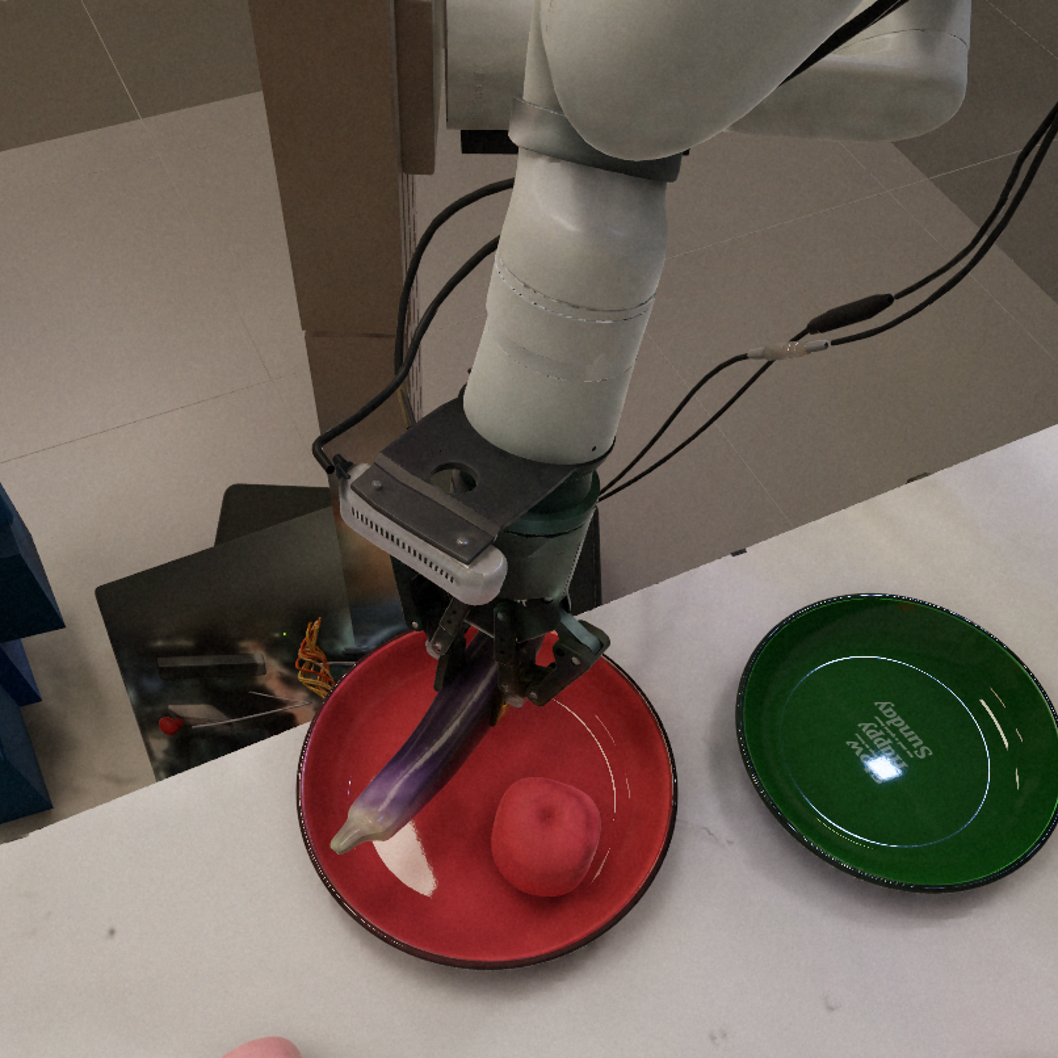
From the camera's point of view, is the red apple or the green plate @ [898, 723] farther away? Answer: The green plate.
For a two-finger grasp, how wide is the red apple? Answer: 2.5 inches.
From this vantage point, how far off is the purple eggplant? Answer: 24.5 inches.
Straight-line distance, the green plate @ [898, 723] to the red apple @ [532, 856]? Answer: 11.8 inches.
